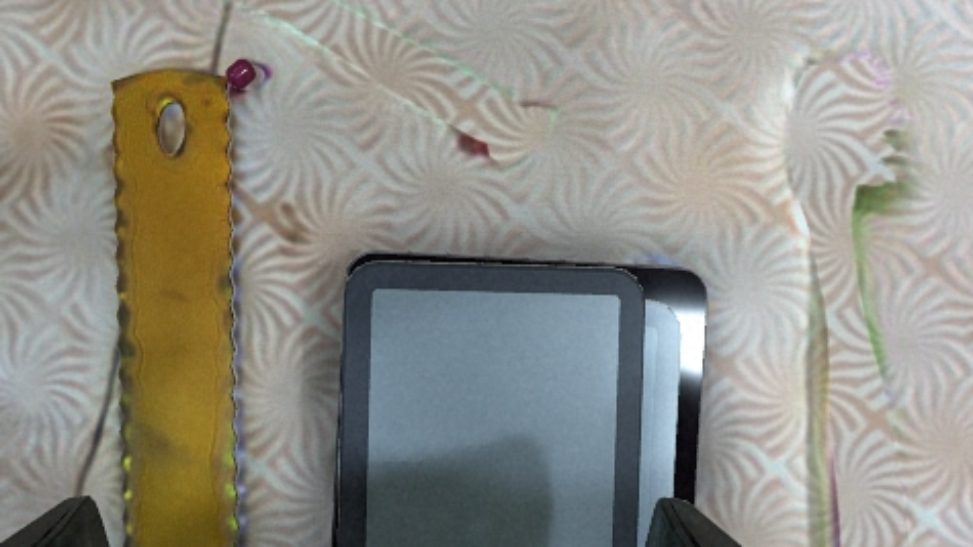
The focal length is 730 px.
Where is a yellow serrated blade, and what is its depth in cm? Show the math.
Location: (193, 265)
Opposite edges: (120, 395), (233, 392)
Span in pixels = √((233 − 120)² + (395 − 392)²) = 113 px
True span ≈ 2.3 cm
Distance = focal length × true span / span in pixels = 730 × 2.3 / 113 = 14.9 cm
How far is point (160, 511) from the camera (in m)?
0.151
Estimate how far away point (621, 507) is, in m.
0.130
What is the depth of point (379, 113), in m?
0.152
